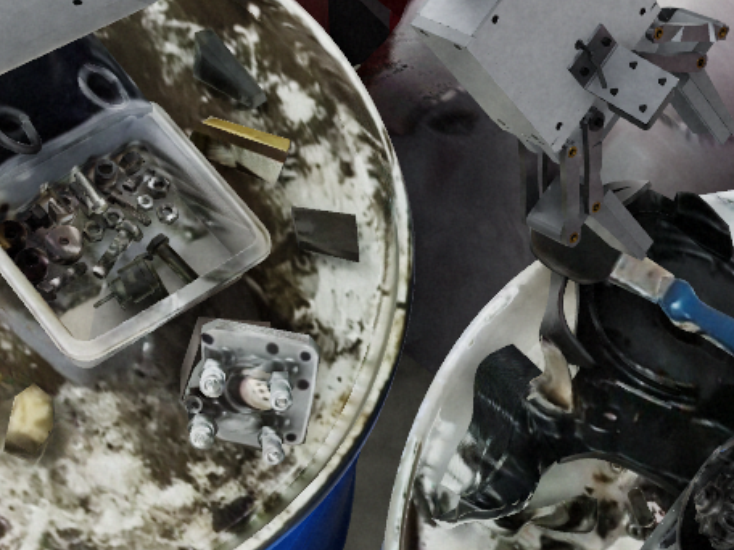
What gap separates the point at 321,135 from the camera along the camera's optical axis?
128.1 centimetres

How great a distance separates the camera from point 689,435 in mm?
1121

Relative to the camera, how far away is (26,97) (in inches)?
46.26

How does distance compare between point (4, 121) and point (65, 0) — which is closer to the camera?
point (65, 0)

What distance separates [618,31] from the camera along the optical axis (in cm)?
93.5

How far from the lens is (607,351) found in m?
1.138

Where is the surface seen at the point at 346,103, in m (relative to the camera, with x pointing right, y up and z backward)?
(-0.013, 0.115, -1.296)

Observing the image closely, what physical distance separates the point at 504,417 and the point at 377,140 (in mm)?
228

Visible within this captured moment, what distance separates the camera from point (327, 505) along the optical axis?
1210 mm

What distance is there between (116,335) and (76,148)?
0.144 metres

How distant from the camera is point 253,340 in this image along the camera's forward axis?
1.097 m

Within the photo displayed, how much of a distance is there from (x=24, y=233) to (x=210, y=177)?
12.0cm

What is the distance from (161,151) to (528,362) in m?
0.267

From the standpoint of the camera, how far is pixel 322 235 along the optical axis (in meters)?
1.222

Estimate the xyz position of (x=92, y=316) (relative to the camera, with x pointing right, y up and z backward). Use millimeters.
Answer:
(-168, -26, -1174)
